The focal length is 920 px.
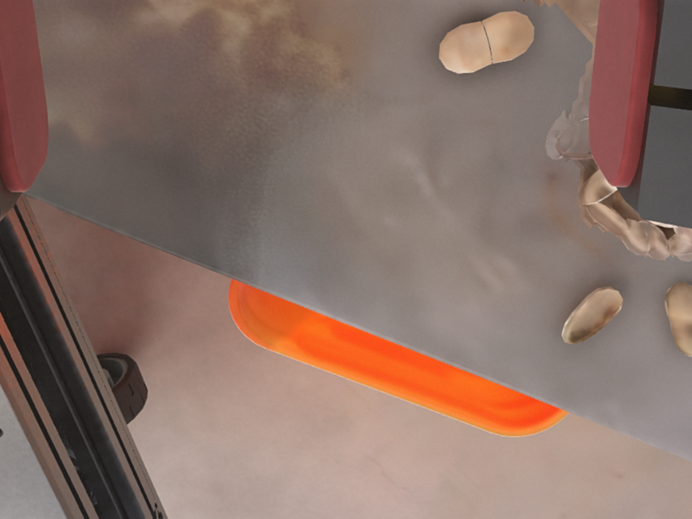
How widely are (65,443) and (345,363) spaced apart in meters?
0.328

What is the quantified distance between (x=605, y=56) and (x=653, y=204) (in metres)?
0.029

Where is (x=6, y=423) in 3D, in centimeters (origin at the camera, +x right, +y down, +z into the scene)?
(-26.4, 12.8, 71.9)

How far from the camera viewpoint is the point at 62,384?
87.5 cm

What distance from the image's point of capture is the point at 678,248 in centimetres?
27.9

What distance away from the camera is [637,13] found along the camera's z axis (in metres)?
0.132

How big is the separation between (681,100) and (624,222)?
0.145 metres

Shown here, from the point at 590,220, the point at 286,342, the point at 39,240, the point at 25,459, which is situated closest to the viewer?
the point at 590,220

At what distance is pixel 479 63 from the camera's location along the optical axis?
9.84 inches

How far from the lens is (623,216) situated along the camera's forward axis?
280 millimetres

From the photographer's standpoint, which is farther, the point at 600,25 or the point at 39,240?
the point at 39,240

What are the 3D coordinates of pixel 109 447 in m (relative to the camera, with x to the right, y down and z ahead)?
(-0.228, 0.181, 0.891)

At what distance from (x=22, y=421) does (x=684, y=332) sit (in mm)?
574

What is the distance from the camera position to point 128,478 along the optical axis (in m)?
0.909

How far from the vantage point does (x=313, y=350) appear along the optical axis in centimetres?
79.9

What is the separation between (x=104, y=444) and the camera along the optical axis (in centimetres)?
89.0

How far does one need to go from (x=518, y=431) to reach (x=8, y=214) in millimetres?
485

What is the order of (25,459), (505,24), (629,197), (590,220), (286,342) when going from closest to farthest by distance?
(629,197), (505,24), (590,220), (25,459), (286,342)

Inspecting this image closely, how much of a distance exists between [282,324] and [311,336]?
0.028 metres

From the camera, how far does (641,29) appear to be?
0.428 ft

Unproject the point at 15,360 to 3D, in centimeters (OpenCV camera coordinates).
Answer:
(-26.4, 8.1, 74.0)

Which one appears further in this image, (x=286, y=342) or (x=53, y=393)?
(x=53, y=393)

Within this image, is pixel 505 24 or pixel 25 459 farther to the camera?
pixel 25 459
